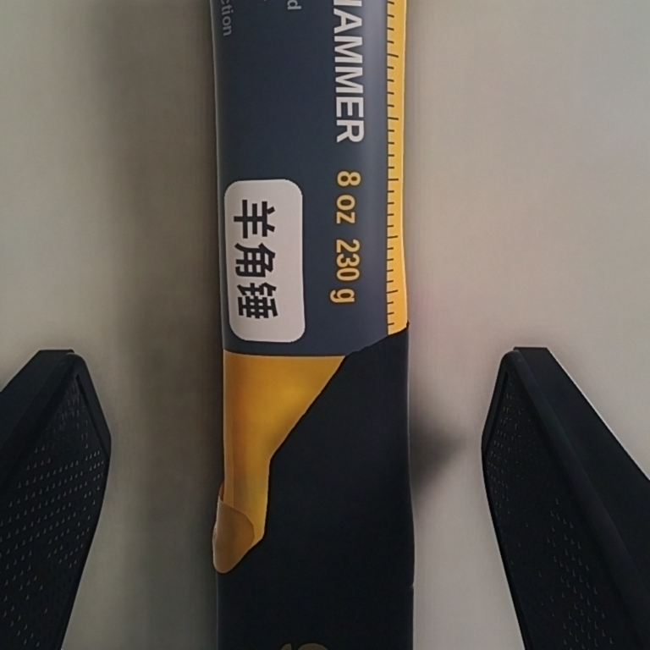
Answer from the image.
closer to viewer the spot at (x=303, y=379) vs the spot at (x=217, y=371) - the spot at (x=303, y=379)
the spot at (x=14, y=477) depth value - 7 cm
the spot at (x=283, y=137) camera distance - 8 cm
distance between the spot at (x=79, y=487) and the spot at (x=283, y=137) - 5 cm
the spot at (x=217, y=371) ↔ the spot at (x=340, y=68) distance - 5 cm
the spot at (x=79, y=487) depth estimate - 9 cm
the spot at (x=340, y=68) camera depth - 8 cm
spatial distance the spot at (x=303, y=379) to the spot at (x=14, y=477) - 3 cm
